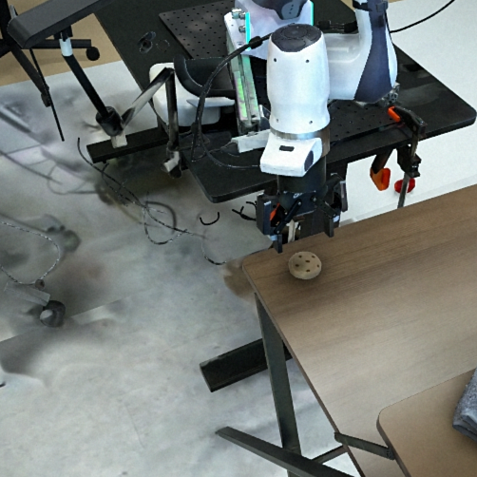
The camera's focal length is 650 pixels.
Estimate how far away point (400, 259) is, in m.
1.12
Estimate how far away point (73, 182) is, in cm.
224.9
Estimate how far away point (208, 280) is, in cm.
197.6
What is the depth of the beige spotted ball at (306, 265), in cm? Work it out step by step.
Actual size ≈ 5.3 cm
Endpoints: (289, 265), (321, 265)
Size in pixels = 321 - 289 = 32 px
Depth = focal length · actual size / size in pixels = 650 · 5.3 / 32 = 107.7 cm
